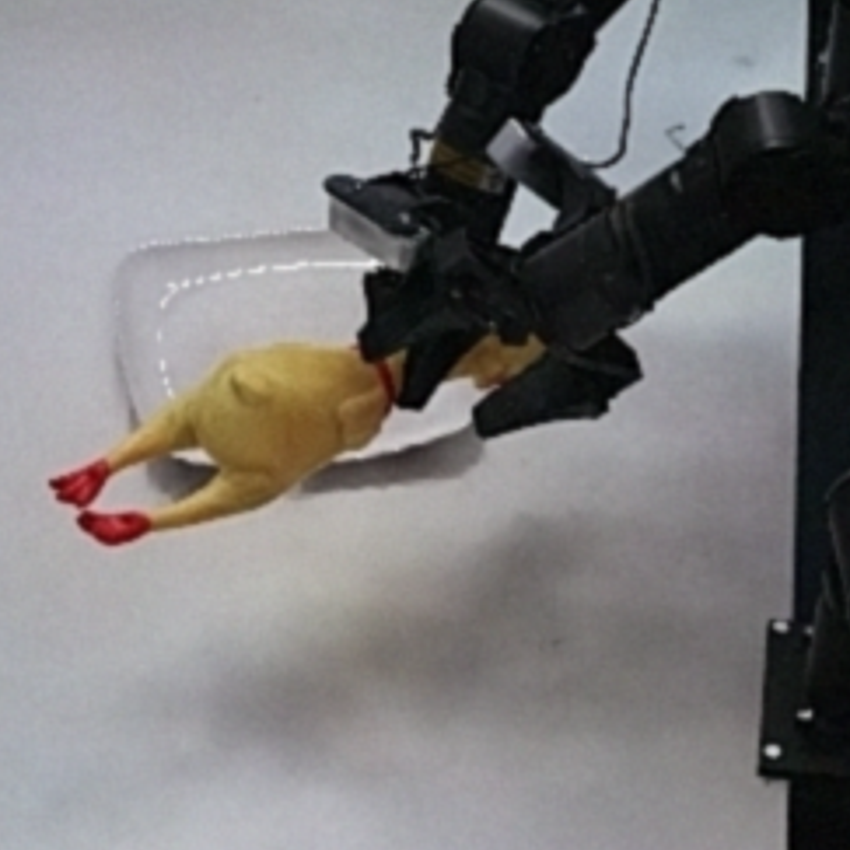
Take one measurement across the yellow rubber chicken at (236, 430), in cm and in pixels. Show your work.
Real size ≈ 8.3 cm
Endpoints: (206, 378), (276, 498)
Apparent size = sqrt((276 - 206)^2 + (498 - 378)^2) = 139 px
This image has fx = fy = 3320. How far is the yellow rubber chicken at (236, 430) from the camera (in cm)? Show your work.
Depth = focal length * real size / apparent size = 3320 * 8.3 / 139 = 198.2 cm
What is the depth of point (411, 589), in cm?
211.4
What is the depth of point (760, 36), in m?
2.56
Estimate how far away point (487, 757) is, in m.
2.01
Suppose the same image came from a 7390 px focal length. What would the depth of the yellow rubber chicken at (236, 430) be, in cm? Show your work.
Depth = focal length * real size / apparent size = 7390 * 8.3 / 139 = 441.3 cm
